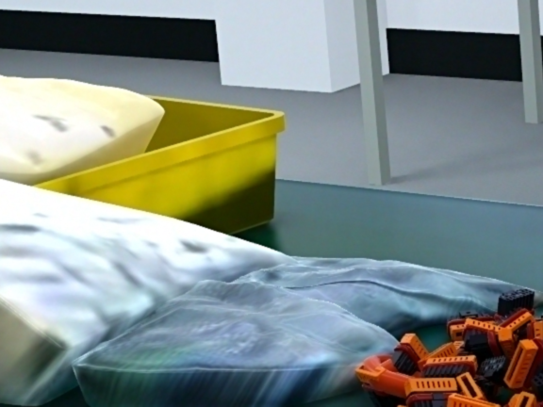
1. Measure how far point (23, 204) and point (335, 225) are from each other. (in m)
I get 0.37 m.
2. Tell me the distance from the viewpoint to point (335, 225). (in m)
2.08 m from the camera.
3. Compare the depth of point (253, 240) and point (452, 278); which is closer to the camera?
Point (452, 278) sits closer.
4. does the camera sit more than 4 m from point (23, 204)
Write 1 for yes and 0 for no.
0
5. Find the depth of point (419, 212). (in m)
2.09 m or so.
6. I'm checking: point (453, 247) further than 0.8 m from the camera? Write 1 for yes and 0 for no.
1
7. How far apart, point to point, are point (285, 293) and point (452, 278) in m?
0.14 m
